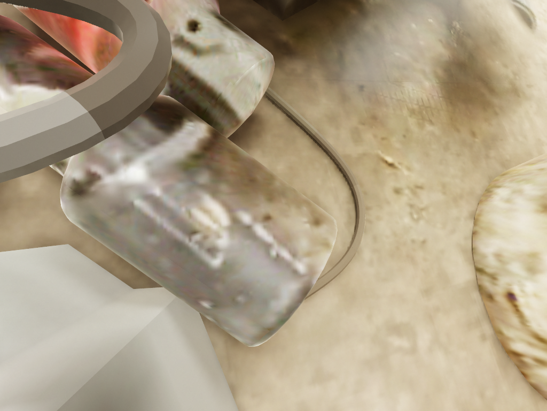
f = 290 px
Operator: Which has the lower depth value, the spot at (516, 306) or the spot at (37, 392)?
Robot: The spot at (37, 392).
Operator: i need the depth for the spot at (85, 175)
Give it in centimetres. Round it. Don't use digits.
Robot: Nine centimetres.
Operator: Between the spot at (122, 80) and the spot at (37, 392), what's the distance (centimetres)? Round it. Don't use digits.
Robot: Five centimetres.
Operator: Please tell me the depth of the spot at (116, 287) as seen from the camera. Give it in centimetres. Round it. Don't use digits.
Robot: Twelve centimetres.
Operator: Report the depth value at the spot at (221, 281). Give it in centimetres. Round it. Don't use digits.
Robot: Nine centimetres.
